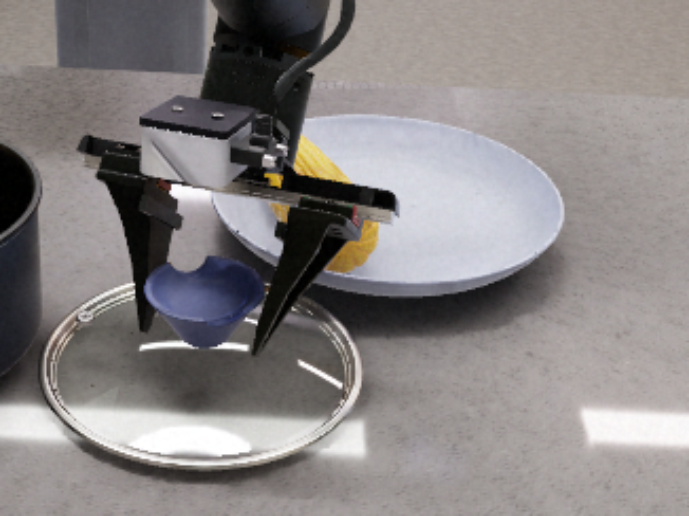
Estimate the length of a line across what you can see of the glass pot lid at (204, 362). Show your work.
True span ≈ 17.1 cm
Opposite edges: (38, 362), (363, 362)
Span in the image = 363 - 38 = 325 px
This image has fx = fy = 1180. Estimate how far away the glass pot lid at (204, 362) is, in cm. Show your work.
Depth = focal length * true span / span in the image = 1180 * 17.1 / 325 = 62.1 cm
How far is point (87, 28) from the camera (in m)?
1.316
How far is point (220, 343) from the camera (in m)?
0.609
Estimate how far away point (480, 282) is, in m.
0.674
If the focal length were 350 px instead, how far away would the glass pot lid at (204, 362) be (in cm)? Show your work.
Depth = focal length * true span / span in the image = 350 * 17.1 / 325 = 18.4 cm
